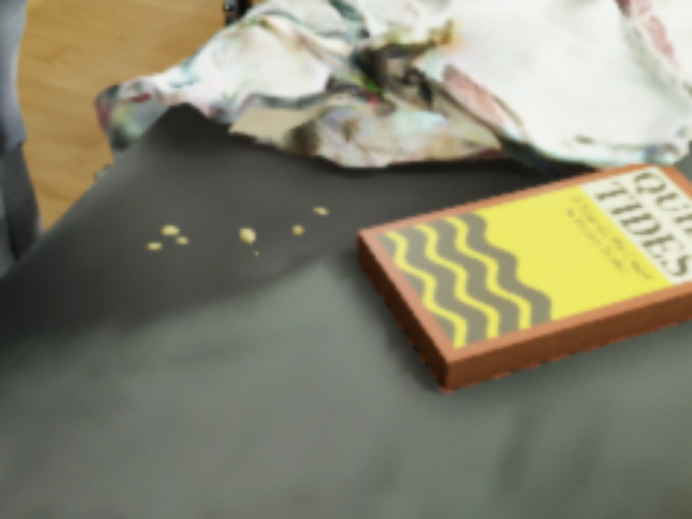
Pick the farther one: the white cloth @ [335, 68] or the point at [60, 121].
the point at [60, 121]
From the camera, how far is the point at [197, 215]?
63 centimetres
The point at [151, 253] and the point at [60, 121]: distance?
99 centimetres
